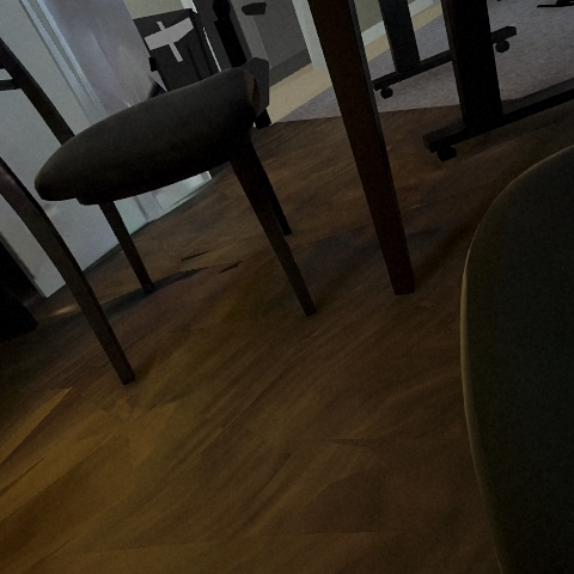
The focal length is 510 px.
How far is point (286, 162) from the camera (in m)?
1.972
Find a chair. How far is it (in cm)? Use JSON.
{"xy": [172, 140], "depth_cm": 88.1}
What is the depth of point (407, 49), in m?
2.092
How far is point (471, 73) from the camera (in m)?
1.342
